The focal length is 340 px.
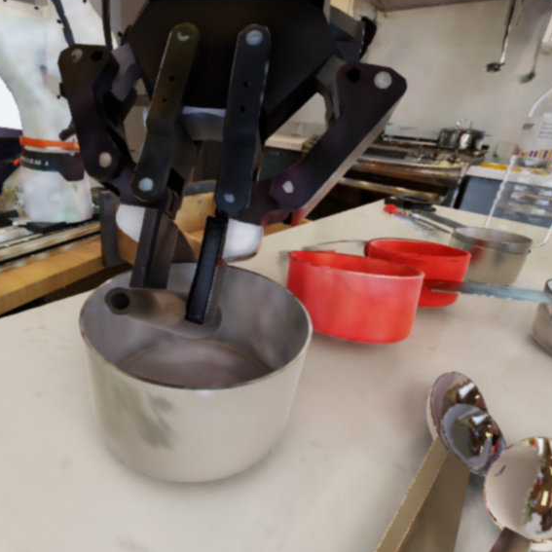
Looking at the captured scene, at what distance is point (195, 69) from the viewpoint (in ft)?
0.385

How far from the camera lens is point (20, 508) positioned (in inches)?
3.84

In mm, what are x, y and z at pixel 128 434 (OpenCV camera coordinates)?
(-49, 49, 106)

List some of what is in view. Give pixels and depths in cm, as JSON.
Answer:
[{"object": "steel measuring cup", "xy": [503, 240], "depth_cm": 34.9}, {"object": "clear water bottle", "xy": [536, 162], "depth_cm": 41.4}, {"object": "red measuring cup", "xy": [349, 299], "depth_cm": 17.6}]

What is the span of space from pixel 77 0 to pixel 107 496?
718 mm

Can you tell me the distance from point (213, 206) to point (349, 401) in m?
0.709

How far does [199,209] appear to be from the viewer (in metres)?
0.779

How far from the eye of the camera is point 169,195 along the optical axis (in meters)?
0.120

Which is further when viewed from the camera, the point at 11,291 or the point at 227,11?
the point at 11,291

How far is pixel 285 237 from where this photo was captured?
366mm

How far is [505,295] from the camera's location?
0.730 feet

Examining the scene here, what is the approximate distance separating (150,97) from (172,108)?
0.023m

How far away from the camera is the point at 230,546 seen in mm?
105

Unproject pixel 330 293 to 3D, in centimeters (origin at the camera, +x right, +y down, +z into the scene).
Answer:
(2.3, 0.7, 17.9)

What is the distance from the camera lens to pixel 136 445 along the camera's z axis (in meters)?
0.107

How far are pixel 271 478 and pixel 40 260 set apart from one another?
64.2cm

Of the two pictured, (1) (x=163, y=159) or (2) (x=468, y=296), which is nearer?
(1) (x=163, y=159)

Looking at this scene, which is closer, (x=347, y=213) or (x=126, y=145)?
(x=126, y=145)
